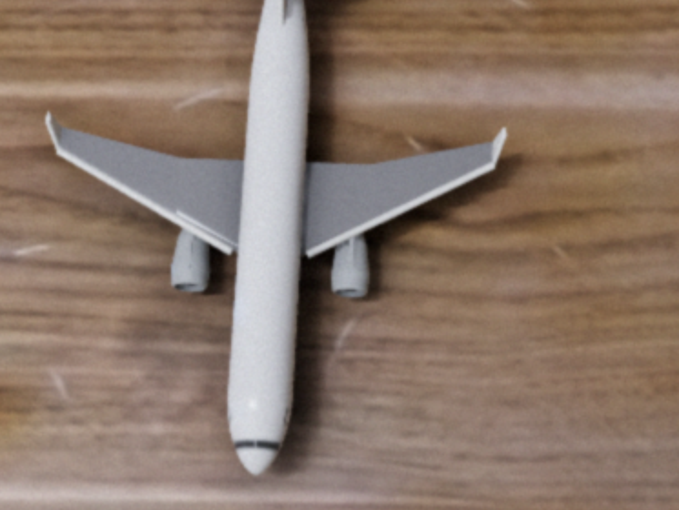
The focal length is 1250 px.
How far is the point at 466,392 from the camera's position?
313 millimetres

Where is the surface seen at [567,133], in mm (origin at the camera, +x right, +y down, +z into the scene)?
(61, -32, 334)

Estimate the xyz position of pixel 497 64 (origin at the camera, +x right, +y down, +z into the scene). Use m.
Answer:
(0.043, -0.052, 0.340)

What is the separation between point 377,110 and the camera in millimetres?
337

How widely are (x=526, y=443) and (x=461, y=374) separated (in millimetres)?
23

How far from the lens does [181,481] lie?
1.010ft

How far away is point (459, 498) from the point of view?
0.306 metres

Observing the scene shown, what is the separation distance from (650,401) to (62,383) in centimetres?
14.7

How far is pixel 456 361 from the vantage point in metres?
0.316

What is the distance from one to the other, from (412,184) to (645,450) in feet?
0.286

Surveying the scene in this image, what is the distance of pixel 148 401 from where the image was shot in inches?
12.36

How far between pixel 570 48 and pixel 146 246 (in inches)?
4.99

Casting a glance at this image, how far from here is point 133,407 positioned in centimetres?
31.4

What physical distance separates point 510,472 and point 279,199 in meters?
0.087

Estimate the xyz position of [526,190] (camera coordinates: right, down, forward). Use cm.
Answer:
(4.9, -1.7, 32.9)

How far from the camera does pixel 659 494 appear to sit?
12.01 inches

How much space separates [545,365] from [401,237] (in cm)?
4.9

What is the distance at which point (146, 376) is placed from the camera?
316mm
